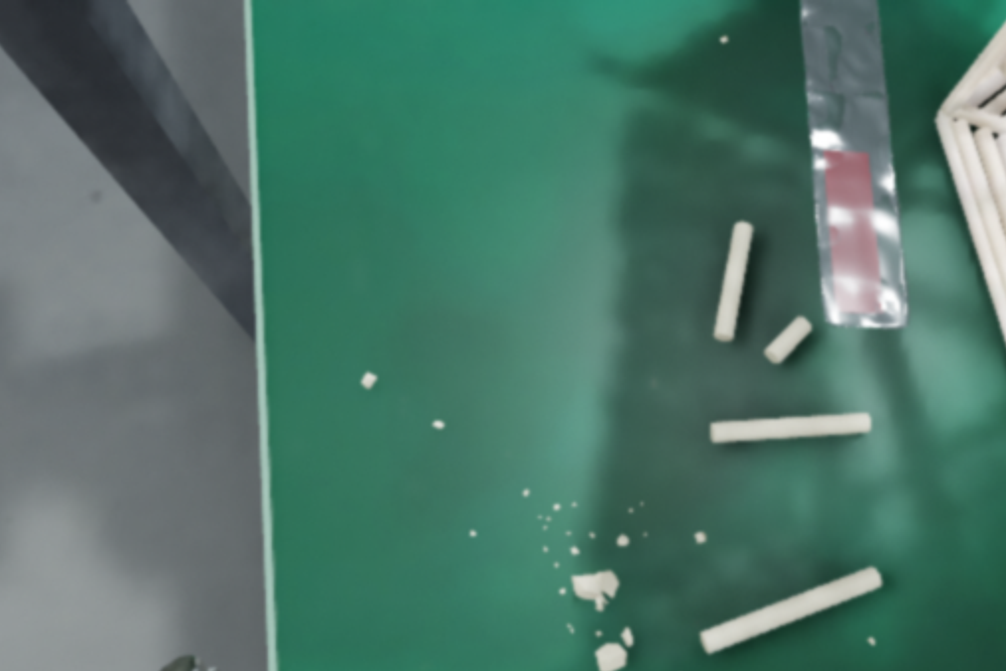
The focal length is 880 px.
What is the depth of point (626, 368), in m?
0.207
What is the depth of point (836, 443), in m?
0.205
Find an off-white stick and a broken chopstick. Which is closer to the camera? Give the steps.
Off-white stick: at (725, 630), depth ~ 18.5 cm
Broken chopstick: at (729, 302), depth ~ 20.9 cm
Depths: 18.5 < 20.9
Closer to the camera: off-white stick
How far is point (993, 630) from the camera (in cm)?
19.5
